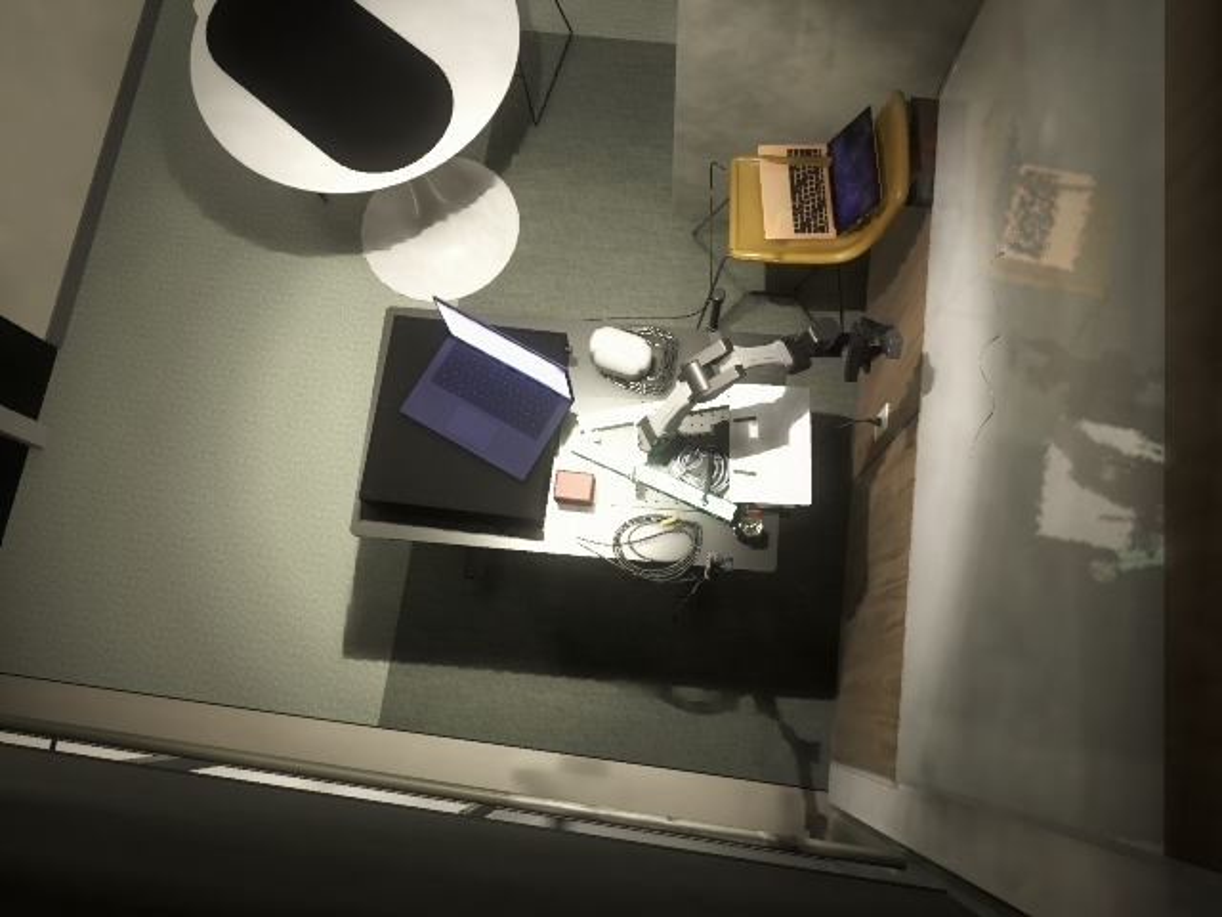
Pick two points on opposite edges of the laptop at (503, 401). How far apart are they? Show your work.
Real size ≈ 35.6 cm
Endpoints: (431, 360), (555, 431)
Apparent size = sqrt((555 - 431)^2 + (431 - 360)^2) = 143 px
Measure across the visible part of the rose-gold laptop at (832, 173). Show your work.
Real size ≈ 34.5 cm
Endpoints: (760, 182), (878, 168)
Apparent size = sqrt((878 - 760)^2 + (182 - 168)^2) = 119 px
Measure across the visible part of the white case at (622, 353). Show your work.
Real size ≈ 15.8 cm
Endpoints: (589, 345), (650, 361)
Apparent size = sqrt((650 - 589)^2 + (361 - 345)^2) = 63 px
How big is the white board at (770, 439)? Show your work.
Real size ≈ 29.9 cm
Endpoints: (770, 385), (770, 503)
Apparent size = 503 - 385 = 118 px
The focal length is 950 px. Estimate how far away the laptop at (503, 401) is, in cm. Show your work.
Distance from the camera = focal length * real size / apparent size = 950 * 35.6 / 143 = 236.5 cm
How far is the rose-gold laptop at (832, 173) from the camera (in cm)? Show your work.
Distance from the camera = focal length * real size / apparent size = 950 * 34.5 / 119 = 275.4 cm
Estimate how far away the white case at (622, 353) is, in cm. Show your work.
Distance from the camera = focal length * real size / apparent size = 950 * 15.8 / 63 = 238.3 cm
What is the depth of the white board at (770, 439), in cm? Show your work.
Distance from the camera = focal length * real size / apparent size = 950 * 29.9 / 118 = 240.7 cm
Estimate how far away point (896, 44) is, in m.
2.524
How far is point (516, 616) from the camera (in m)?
3.253
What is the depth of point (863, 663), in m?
2.750
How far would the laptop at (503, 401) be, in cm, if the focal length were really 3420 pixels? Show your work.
Distance from the camera = focal length * real size / apparent size = 3420 * 35.6 / 143 = 851.4 cm
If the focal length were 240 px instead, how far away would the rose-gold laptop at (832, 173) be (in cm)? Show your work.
Distance from the camera = focal length * real size / apparent size = 240 * 34.5 / 119 = 69.6 cm
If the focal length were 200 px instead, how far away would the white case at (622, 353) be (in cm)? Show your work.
Distance from the camera = focal length * real size / apparent size = 200 * 15.8 / 63 = 50.2 cm
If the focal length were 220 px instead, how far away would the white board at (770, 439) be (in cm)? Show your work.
Distance from the camera = focal length * real size / apparent size = 220 * 29.9 / 118 = 55.7 cm
